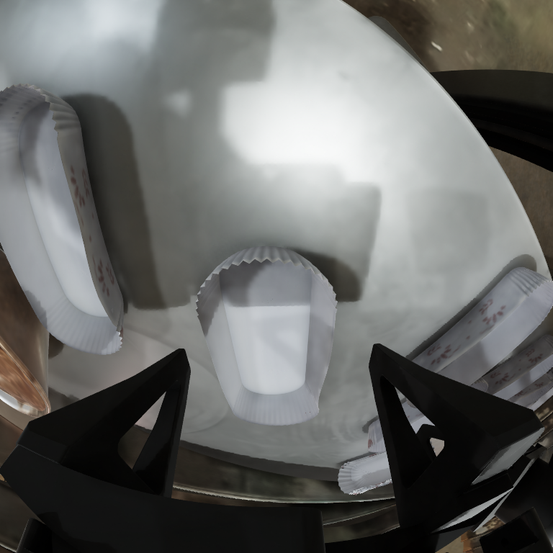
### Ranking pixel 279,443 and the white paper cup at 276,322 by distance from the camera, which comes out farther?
pixel 279,443

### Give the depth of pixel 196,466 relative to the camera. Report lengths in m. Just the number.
0.26

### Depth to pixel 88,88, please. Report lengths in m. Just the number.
0.08

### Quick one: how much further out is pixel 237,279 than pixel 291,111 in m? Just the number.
0.05

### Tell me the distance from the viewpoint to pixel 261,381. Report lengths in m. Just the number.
0.19

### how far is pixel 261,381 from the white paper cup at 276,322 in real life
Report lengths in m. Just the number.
0.06

